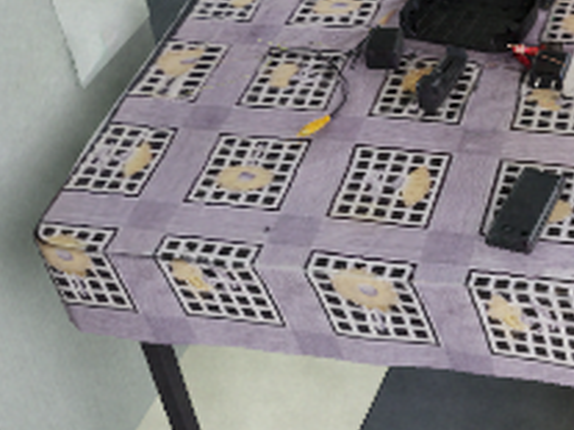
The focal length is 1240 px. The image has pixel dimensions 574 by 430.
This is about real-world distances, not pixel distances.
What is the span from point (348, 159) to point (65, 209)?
0.350 m

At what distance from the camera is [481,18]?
5.682 ft

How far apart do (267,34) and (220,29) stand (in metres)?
0.074

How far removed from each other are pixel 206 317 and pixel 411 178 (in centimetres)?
29.8

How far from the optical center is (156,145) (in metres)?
1.615

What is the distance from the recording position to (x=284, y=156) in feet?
5.107

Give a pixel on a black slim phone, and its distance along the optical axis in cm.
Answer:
(531, 217), 137.1 cm

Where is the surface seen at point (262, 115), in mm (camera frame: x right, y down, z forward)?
(-31, -130, 1634)

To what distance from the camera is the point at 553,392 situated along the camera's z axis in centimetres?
211.5

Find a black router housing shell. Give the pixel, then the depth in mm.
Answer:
[497, 15], 1731 mm

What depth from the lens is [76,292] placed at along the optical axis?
1534 millimetres

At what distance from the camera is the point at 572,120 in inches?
59.96

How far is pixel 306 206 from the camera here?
1.475 m

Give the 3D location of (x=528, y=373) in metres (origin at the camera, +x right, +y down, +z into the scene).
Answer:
(0.277, 0.181, 1.396)

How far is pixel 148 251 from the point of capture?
1454mm
